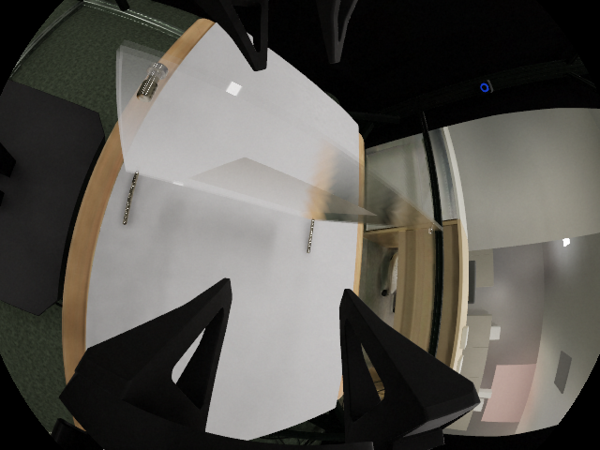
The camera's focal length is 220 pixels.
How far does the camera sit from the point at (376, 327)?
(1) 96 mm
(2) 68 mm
(2)
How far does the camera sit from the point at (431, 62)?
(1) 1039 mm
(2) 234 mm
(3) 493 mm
(1)
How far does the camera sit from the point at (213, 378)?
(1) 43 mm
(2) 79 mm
(2)
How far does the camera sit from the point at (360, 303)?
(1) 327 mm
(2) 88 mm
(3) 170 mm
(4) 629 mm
(2)
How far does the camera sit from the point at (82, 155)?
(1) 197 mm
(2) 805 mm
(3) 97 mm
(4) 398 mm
(4)
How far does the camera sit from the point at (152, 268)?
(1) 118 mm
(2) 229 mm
(2)
